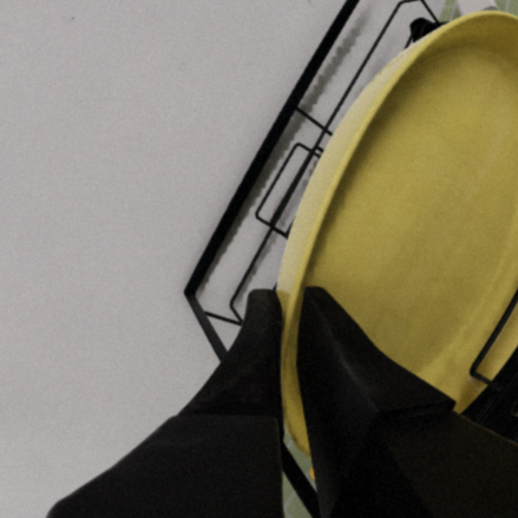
**Tell me whether the jaws would still fall short of the black dish rack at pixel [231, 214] once pushed 360mm along their axis. Return JSON.**
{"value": false}

**My fingers vs the black dish rack: how far apart, left to right, in mm? Return JSON. Use signs: + is left.**
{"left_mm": 26}

